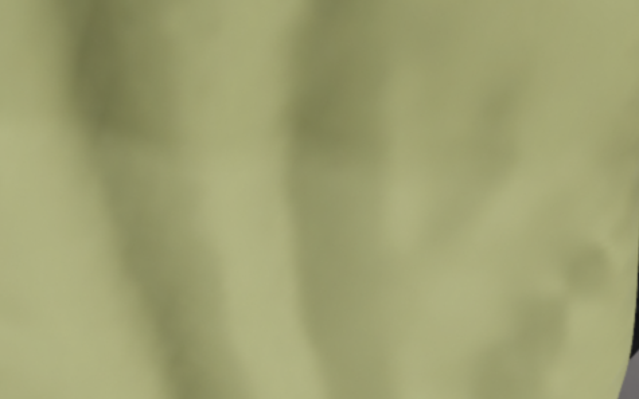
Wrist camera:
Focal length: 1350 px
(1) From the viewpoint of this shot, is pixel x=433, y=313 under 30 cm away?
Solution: Yes
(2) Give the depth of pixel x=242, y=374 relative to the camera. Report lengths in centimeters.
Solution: 16.1
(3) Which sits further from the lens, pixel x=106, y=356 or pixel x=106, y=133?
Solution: pixel x=106, y=356
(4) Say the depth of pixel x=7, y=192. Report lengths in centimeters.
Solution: 13.4
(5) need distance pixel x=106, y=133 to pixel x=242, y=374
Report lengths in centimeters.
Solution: 4.1
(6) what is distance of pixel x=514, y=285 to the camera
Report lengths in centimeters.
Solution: 15.2
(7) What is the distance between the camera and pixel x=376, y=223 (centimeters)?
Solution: 13.9
